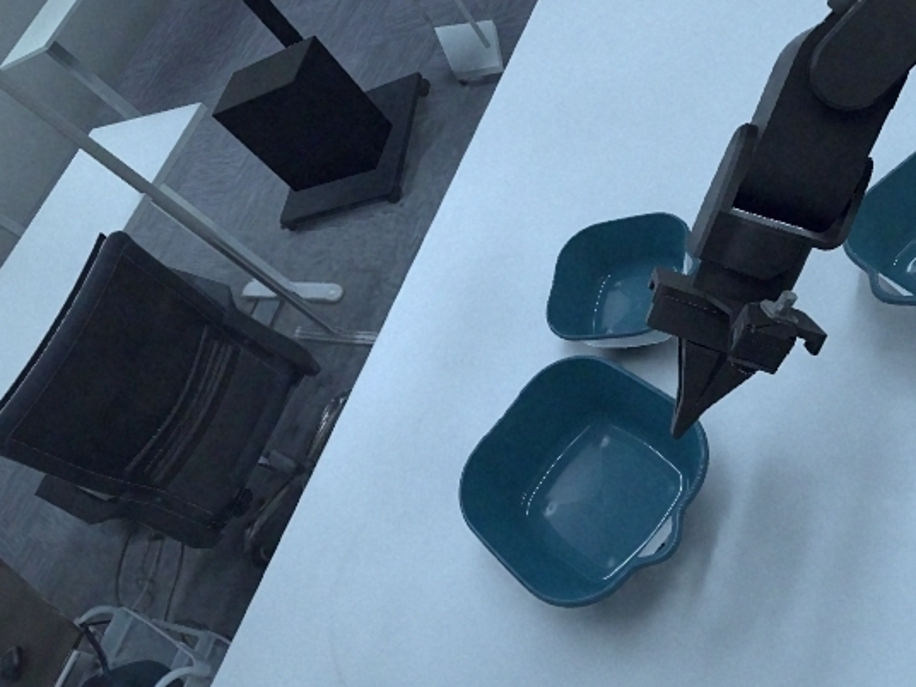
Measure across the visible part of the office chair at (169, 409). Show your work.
True size ≈ 53.6 cm
Opposite edges: (109, 520), (232, 295)
Size in pixels = √((232 − 109)² + (520 − 295)²) = 256 px
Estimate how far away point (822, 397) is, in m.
0.64
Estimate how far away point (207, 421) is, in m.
1.56
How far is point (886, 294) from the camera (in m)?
0.58
